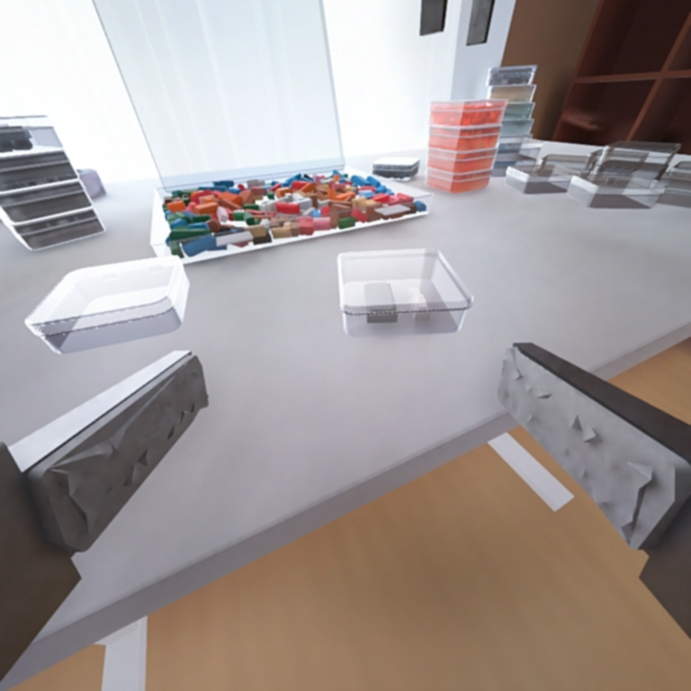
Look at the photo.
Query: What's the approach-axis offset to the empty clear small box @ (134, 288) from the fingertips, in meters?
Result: The empty clear small box @ (134, 288): 0.07 meters.
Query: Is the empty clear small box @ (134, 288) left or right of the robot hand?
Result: left
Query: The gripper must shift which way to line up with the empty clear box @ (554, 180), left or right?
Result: Right, no doubt.
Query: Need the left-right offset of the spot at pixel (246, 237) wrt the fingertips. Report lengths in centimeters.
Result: Best guess: 7 centimeters left.
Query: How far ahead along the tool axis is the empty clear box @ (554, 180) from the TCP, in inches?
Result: Looks like 11 inches.
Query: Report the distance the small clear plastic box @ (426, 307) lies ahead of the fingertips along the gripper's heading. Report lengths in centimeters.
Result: 5 centimeters from the fingertips.
